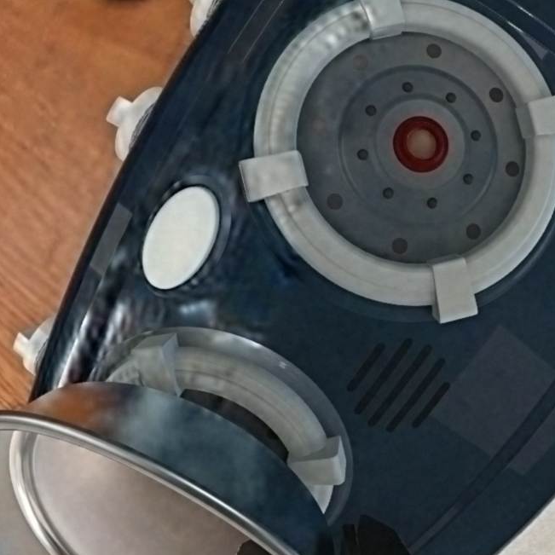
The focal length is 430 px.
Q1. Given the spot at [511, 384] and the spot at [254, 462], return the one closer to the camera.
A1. the spot at [254, 462]

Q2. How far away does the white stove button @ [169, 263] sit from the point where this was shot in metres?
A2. 0.110 m

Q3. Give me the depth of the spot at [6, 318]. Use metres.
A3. 0.175 m

